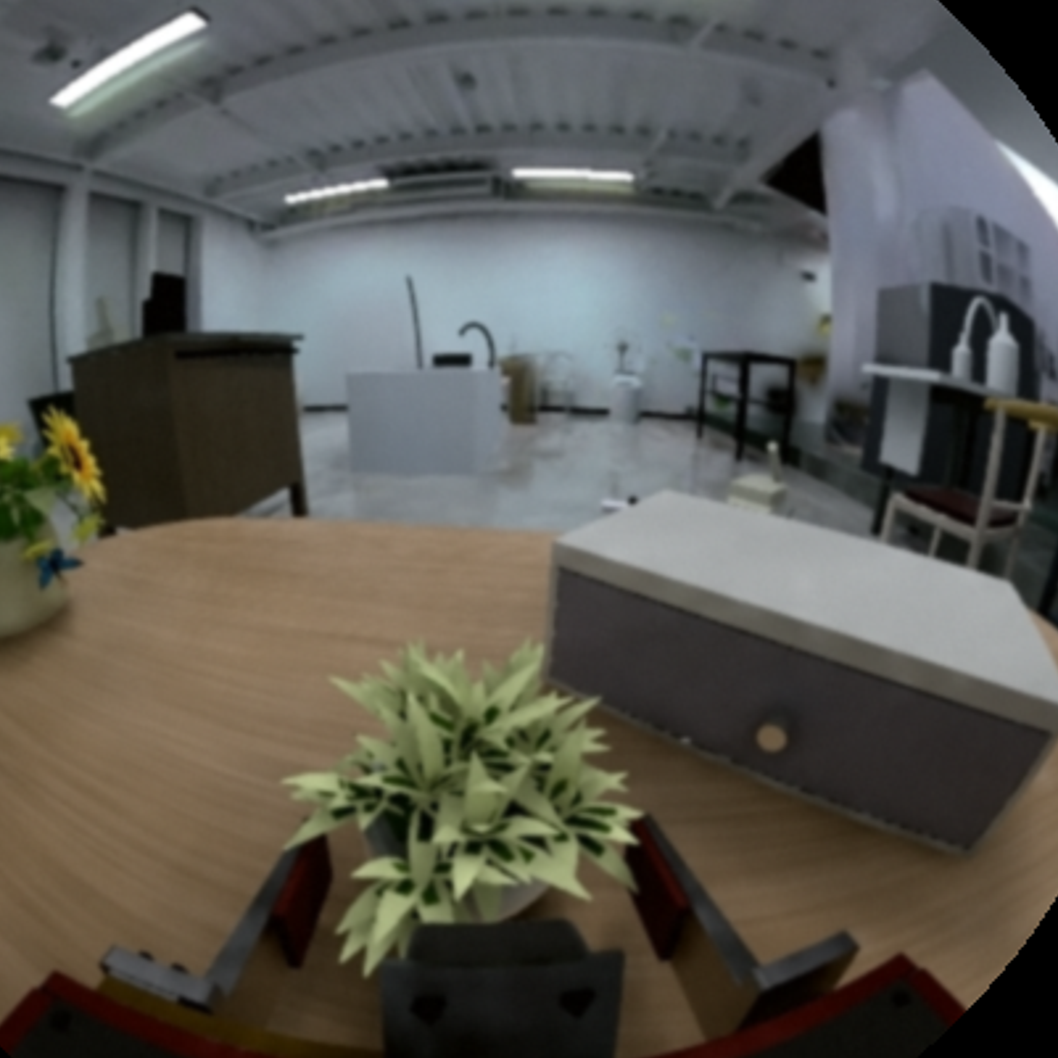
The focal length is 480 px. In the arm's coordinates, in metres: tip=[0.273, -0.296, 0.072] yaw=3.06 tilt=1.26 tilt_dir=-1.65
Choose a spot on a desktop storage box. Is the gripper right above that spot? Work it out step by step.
Desktop storage box: at (858, 713)
Where the gripper would land: (477, 895)
Offset right in the image ≈ 0.143 m
Offset up in the image ≈ 0.017 m
Image right, in the arm's axes = (cos(yaw), sin(yaw)) = (cos(3.06), sin(3.06)) = (-0.997, 0.082)
Image up, in the arm's axes = (-sin(yaw), cos(yaw)) = (-0.082, -0.997)
Move = offset right × image right + offset up × image up = 0.143 × (-0.997, 0.082) + 0.017 × (-0.082, -0.997) = (-0.144, -0.005) m
Target = tip + move = (0.273, -0.296) + (-0.144, -0.005) = (0.129, -0.301) m
Distance to move = √((-0.144)² + (-0.005)²) = 0.144 m
Lined up (within 0.02 m)? 0.144 ≥ 0.02, so no
